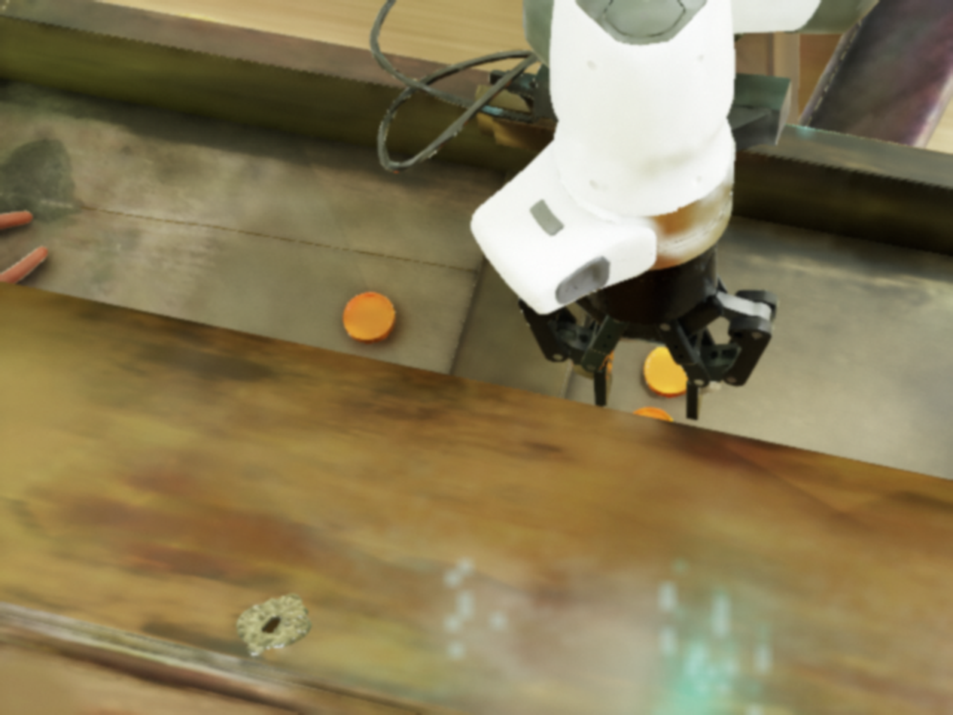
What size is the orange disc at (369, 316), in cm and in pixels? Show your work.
Actual span ≈ 3.2 cm
Edges: (350, 336), (387, 299)
Span in the image = √((387 - 350)² + (336 - 299)²) = 52 px
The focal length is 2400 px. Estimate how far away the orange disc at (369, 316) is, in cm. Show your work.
Depth = focal length × actual span / span in the image = 2400 × 3.2 / 52 = 147.7 cm
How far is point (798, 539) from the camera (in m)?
1.159
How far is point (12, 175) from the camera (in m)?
1.526
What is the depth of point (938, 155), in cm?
136.6
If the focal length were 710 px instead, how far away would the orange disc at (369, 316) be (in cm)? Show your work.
Depth = focal length × actual span / span in the image = 710 × 3.2 / 52 = 43.7 cm
